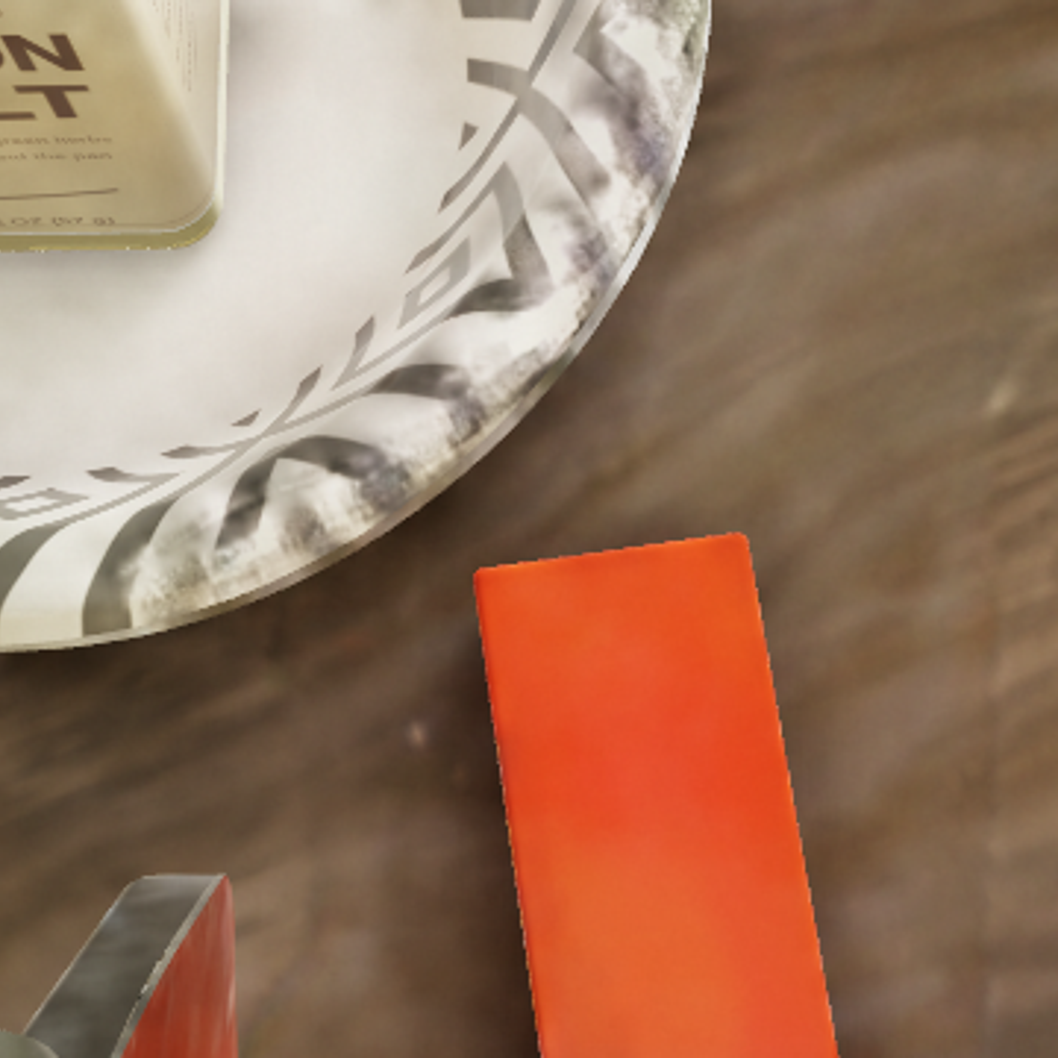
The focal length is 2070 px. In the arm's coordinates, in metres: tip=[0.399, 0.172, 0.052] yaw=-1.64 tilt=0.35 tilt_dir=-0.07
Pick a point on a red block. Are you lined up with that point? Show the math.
Red block: at (674, 700)
Going straight down, the gripper lands at: (660, 1007)
Error right in the image ≈ 0.001 m
Error up in the image ≈ 0.030 m
Image right, in the arm's axes = (cos(yaw), sin(yaw)) = (cos(-1.64), sin(-1.64)) = (-0.069, -0.998)
Image up, in the arm's axes = (-sin(yaw), cos(yaw)) = (0.998, -0.069)
Move = error right * image right + error up * image up = 0.001 * (-0.069, -0.998) + 0.030 * (0.998, -0.069) = (0.030, -0.003) m
New position = tip + move = (0.399, 0.172) + (0.030, -0.003) = (0.429, 0.169) m
Length of the move = sqrt(0.030^2 + (-0.003)^2) = 0.030 m
Lined up (within 0.02 m)? 0.030 >= 0.02, so no
